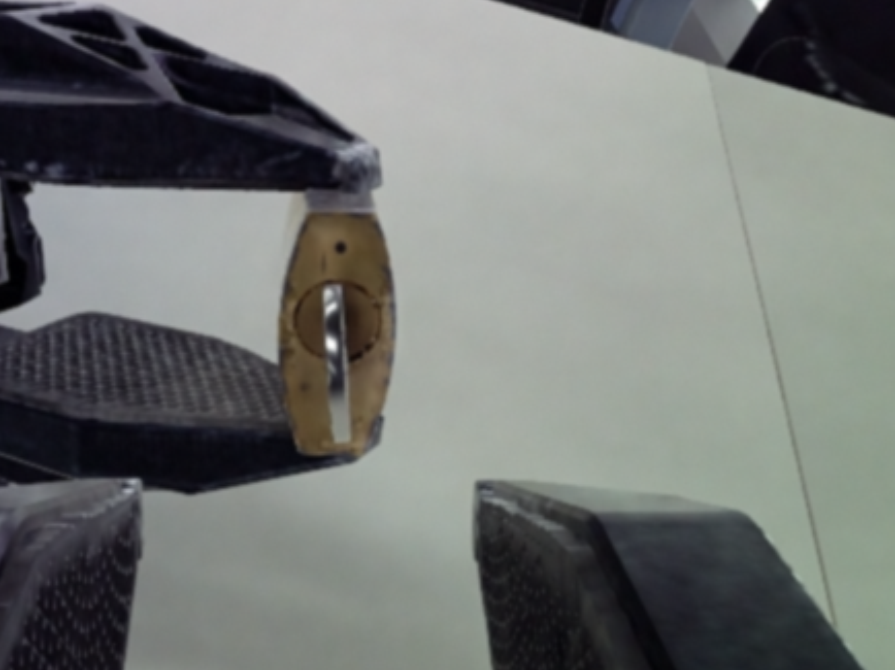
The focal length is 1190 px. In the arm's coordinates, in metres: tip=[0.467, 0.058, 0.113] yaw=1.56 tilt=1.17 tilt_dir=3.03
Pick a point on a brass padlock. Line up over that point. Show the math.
Brass padlock: pixel (349, 293)
Spot straight below the gripper: below the picture
Gap right in the picture ≈ 0.005 m
Gap up in the picture ≈ 0.031 m
Picture right, in the arm's axes = (cos(yaw), sin(yaw)) = (cos(1.56), sin(1.56)) = (0.011, 1.000)
Picture up, in the arm's axes = (-sin(yaw), cos(yaw)) = (-1.000, 0.011)
Move = gap right × picture right + gap up × picture up = 0.005 × (0.011, 1.000) + 0.031 × (-1.000, 0.011) = (-0.031, 0.005) m
New position = tip + move = (0.467, 0.058) + (-0.031, 0.005) = (0.436, 0.063) m
Distance to move = √((-0.031)² + 0.005²) = 0.031 m
Already lined up (within 0.02 m)? 0.031 ≥ 0.02, so no
